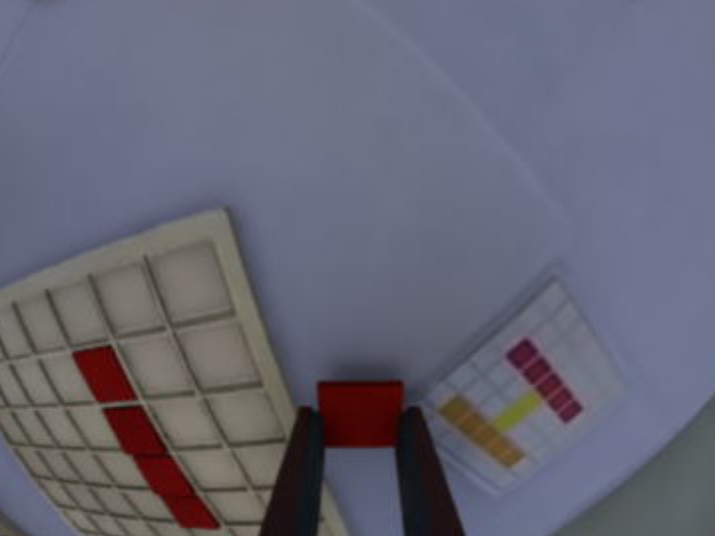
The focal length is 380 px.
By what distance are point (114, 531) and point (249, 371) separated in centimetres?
19.4

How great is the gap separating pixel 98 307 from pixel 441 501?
13.4 centimetres

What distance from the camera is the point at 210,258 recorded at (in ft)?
0.390

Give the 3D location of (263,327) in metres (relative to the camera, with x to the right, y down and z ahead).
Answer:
(-0.032, 0.020, 0.125)

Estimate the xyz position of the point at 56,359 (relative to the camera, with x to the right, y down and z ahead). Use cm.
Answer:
(-13.9, 4.2, 13.3)

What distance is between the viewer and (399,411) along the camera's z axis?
11.0 cm

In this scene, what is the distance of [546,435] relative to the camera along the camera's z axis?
145 millimetres

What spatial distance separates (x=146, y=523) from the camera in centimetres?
16.6

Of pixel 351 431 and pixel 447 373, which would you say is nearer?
pixel 351 431

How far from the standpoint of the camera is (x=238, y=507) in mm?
158

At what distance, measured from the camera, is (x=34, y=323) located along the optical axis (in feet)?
0.418

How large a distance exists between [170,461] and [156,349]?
0.060m

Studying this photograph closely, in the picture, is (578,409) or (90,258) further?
(578,409)

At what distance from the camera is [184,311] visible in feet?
0.409

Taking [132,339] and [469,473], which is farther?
[469,473]

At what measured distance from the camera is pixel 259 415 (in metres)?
0.138

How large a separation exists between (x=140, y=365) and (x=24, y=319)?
0.069 m
